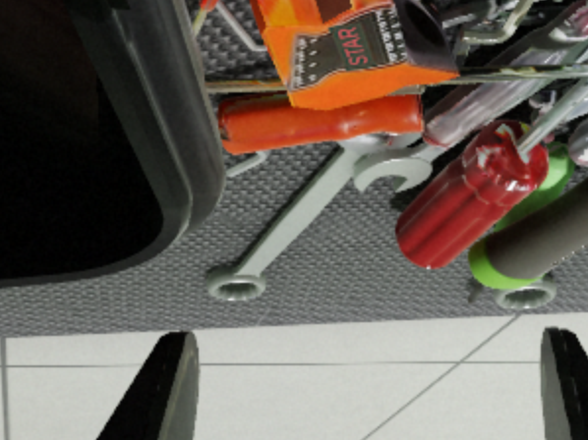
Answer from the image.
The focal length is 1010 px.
### From this vantage point, how far off is the long screwdriver at pixel (x=459, y=220) (centimetres)? A rough figure will do.
approximately 39 centimetres

### Where along the depth axis is the spot at (x=32, y=330), counting from the camera (centimetres)? A rough figure will do.
approximately 56 centimetres

### distance from camera to the spot at (x=276, y=395) (centimetres)? A rough figure will do.
approximately 74 centimetres

### Of the spot at (x=42, y=103) and the spot at (x=555, y=407), which has the smaller depth?
the spot at (x=555, y=407)

### Where along the depth axis is the spot at (x=231, y=55), counting from the camera (centimetres)? A rough figure will do.
approximately 34 centimetres

### What distance separates the spot at (x=394, y=203) from the camera (centimetres)? A rough figure will do.
approximately 45 centimetres

